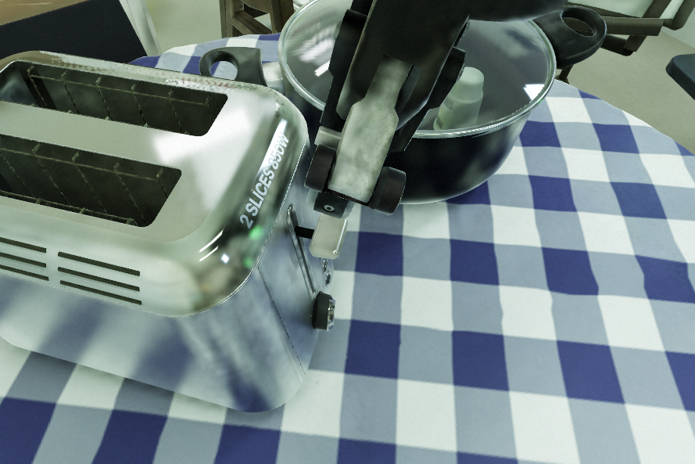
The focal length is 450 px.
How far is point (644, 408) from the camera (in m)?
0.318
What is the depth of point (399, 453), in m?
0.303
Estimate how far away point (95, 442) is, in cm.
30.9
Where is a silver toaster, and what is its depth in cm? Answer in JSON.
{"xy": [182, 283], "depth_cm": 18.3}
